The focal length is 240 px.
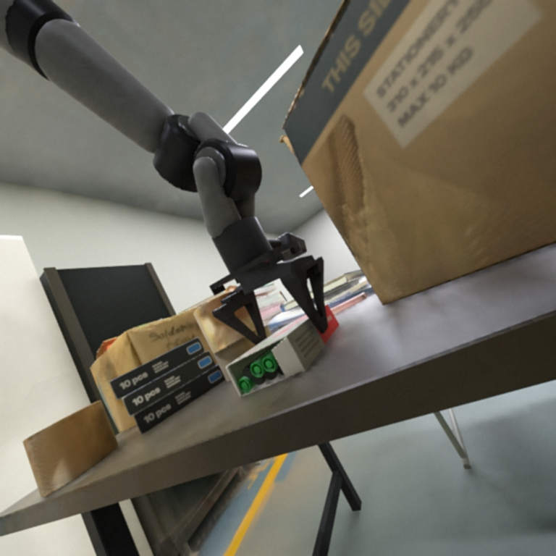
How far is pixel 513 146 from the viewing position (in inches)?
6.45

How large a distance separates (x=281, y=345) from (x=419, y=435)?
134.2 centimetres

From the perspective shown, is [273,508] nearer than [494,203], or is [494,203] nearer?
[494,203]

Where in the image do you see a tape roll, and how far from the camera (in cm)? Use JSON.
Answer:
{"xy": [95, 436], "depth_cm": 32.3}

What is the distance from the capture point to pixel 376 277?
0.280 m

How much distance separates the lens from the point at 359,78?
0.718 feet

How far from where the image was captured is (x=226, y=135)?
0.242 meters

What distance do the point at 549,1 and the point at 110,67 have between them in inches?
13.09

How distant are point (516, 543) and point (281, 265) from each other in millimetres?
1024

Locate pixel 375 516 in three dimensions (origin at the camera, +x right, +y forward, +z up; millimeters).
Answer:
(361, 891, -884)

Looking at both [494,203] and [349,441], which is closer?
[494,203]

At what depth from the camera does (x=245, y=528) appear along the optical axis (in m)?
1.169

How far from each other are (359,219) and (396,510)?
44.88 inches

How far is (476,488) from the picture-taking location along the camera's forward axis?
2.628 ft

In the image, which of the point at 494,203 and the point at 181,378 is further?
the point at 181,378

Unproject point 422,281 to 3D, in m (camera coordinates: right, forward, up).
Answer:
(0.145, 0.241, -0.004)

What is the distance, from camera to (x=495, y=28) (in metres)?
0.153

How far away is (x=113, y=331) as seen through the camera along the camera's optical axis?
1.436m
